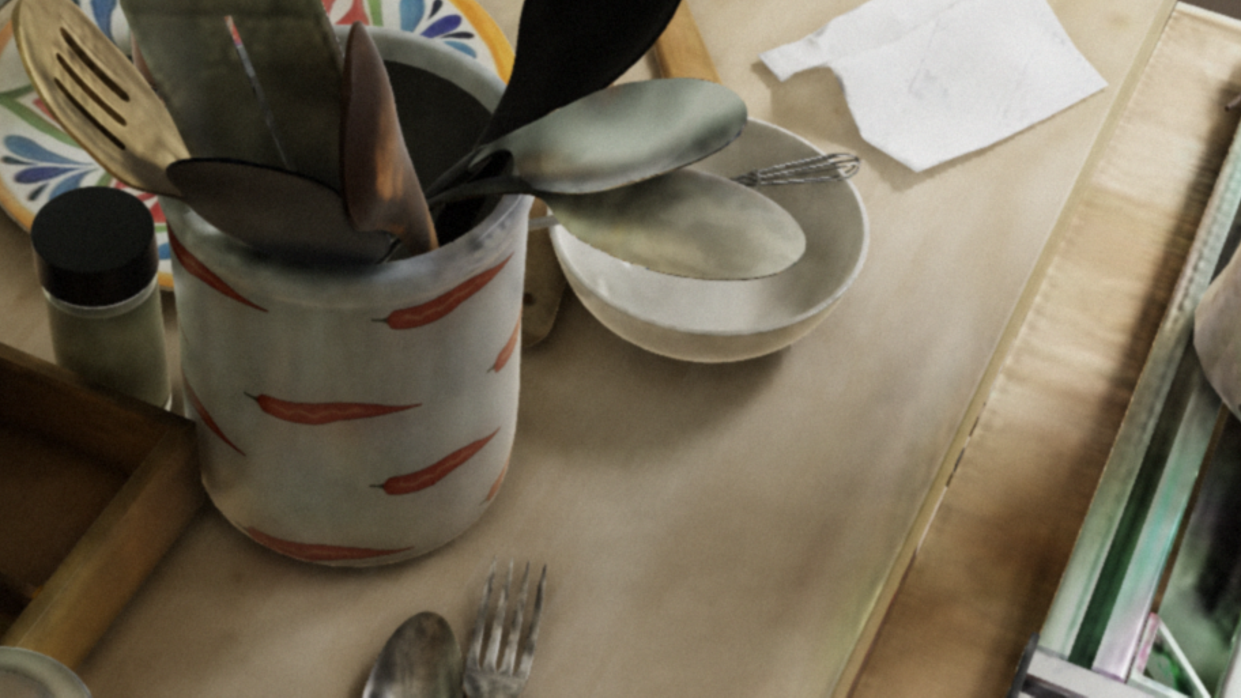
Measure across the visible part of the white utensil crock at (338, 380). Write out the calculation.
Physical size ≈ 13.3 cm
Edges: (182, 380), (519, 380)
Apparent size = 519 − 182 = 337 px
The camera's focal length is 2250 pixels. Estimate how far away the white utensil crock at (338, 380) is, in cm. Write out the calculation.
Distance = focal length × physical size / apparent size = 2250 × 13.3 / 337 = 88.8 cm
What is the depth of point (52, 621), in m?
0.84
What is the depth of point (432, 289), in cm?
80.9
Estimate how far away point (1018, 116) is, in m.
1.14
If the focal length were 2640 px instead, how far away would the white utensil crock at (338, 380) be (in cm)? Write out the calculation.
Distance = focal length × physical size / apparent size = 2640 × 13.3 / 337 = 104.2 cm
